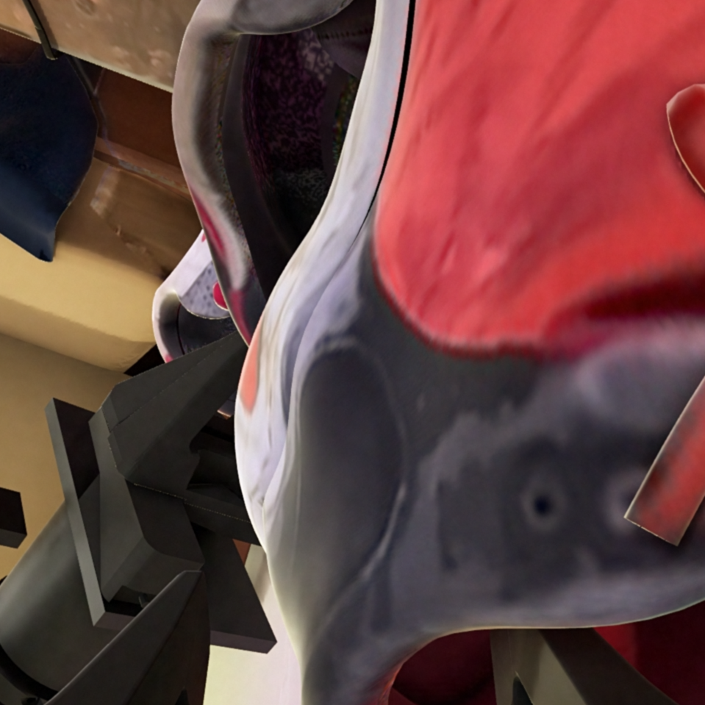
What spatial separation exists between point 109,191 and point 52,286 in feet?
0.531

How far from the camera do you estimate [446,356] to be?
3.39 inches

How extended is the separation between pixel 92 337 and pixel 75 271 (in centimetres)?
23.2

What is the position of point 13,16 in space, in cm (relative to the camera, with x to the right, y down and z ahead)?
(-15.1, -15.0, 35.0)

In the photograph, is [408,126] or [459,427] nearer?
[459,427]

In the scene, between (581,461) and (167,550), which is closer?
(581,461)

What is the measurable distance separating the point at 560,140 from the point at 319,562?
5.8 centimetres

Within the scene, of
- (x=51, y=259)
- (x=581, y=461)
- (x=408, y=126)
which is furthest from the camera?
(x=51, y=259)

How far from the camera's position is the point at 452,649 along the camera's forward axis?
0.158 meters

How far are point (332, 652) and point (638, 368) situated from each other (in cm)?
4.7

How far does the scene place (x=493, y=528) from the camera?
0.071 metres

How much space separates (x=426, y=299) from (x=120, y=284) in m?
0.876

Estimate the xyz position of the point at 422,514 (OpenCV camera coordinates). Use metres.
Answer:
(0.007, 0.017, 0.082)

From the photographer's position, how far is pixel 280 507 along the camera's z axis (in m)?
0.122

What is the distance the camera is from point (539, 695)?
8.3 centimetres

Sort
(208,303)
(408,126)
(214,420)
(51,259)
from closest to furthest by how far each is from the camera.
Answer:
(408,126) < (214,420) < (208,303) < (51,259)

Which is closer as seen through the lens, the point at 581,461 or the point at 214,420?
the point at 581,461

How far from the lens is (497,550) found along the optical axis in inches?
2.76

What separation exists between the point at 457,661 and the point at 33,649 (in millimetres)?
161

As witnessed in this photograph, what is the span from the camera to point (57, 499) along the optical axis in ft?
3.885

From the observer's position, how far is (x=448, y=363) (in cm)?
8.5

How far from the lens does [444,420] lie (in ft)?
0.274

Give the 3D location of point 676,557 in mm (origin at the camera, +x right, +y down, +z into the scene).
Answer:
(23, 15, 57)
